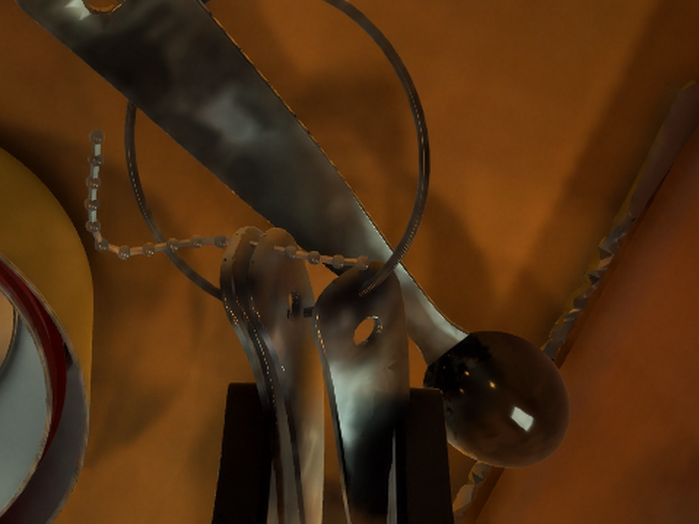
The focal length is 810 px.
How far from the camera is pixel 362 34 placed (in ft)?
0.50

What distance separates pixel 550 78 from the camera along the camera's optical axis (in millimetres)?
164

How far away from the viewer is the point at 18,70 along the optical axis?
0.15 m

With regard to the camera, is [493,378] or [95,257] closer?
[493,378]

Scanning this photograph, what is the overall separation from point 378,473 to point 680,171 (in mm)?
105

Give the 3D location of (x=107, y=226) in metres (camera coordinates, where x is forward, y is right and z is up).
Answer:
(0.163, -0.049, 0.007)

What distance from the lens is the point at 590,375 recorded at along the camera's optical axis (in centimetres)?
18.6

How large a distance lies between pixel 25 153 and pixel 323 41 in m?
0.06

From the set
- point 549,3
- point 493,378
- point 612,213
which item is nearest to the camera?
point 493,378

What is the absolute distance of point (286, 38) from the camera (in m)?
0.15

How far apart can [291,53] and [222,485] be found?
8.6 centimetres

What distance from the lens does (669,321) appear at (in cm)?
16.6

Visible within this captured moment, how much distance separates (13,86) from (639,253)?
133 millimetres

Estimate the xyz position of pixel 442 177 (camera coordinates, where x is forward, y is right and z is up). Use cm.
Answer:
(17.0, 1.9, 1.8)

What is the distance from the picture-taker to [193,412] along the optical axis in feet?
0.61

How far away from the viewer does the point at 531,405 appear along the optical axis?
14.1 centimetres

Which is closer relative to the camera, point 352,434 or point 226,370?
point 352,434
